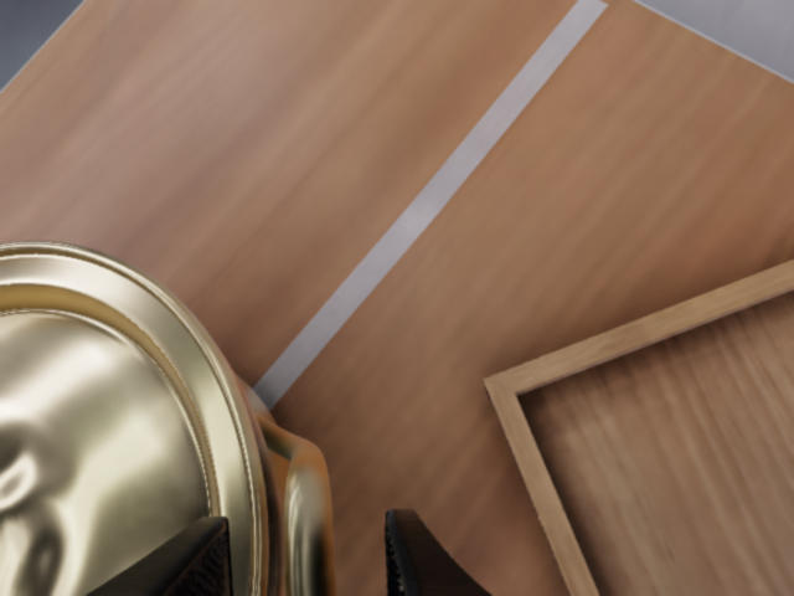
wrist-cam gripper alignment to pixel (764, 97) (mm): right: 158 and up: 112
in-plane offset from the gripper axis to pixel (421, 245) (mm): right: 32 and up: 58
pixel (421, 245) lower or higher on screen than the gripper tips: higher
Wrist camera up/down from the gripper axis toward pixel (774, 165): up
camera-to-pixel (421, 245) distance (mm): 216
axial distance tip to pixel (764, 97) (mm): 99
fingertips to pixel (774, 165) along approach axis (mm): 89
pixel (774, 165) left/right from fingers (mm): right: 156
